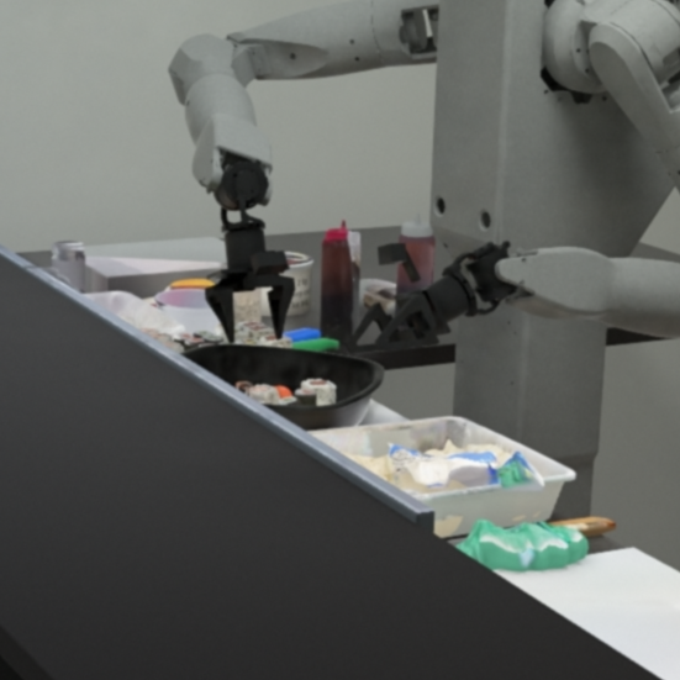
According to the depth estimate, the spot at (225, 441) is 6 feet from the camera.
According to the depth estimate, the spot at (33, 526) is 5 feet from the camera.
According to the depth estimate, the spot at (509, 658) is 4 feet from the camera.
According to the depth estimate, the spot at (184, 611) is 5 feet from the camera.
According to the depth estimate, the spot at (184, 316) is 11 feet from the camera.
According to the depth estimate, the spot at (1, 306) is 8 feet from the camera.
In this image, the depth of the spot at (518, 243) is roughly 10 feet.
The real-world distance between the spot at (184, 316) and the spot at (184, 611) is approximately 6 feet.
